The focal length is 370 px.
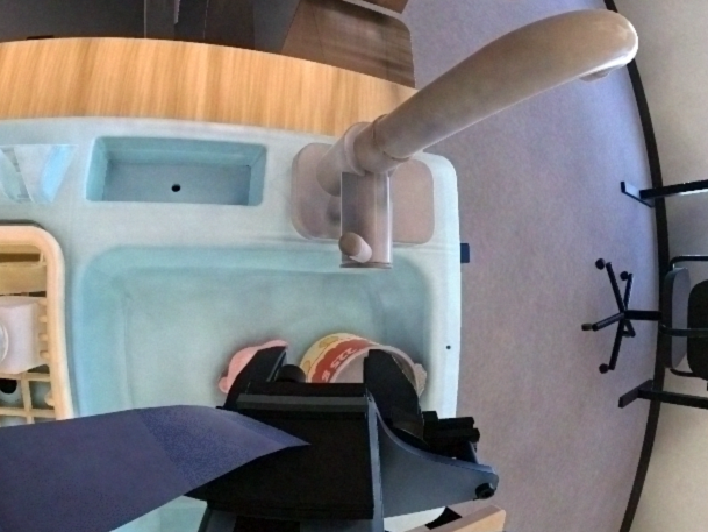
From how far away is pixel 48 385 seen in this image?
173 millimetres

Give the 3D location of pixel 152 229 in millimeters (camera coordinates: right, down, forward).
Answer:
(-98, -18, 165)

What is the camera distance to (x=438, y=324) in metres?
0.24

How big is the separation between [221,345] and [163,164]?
0.12 meters

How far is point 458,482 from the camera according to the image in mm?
87

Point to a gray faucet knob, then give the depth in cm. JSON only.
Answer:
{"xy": [358, 246], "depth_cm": 12.7}

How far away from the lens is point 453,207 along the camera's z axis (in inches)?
9.81

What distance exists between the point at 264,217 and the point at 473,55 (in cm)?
13.3

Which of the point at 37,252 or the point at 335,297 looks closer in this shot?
the point at 37,252

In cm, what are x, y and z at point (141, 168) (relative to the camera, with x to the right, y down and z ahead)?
(-12.7, -6.0, 19.5)

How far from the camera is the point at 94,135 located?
15.1cm

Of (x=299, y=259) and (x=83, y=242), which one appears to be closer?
(x=83, y=242)

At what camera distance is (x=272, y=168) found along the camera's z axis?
0.19 m

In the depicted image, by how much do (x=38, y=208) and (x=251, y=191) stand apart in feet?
0.40

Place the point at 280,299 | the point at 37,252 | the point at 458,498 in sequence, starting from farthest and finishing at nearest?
the point at 280,299 > the point at 37,252 > the point at 458,498

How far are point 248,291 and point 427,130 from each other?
16.4 centimetres

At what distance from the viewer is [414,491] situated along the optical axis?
8.8 cm

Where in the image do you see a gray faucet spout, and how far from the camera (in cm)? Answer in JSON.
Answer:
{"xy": [536, 55], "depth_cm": 7.6}

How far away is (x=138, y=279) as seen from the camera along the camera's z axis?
0.20 metres
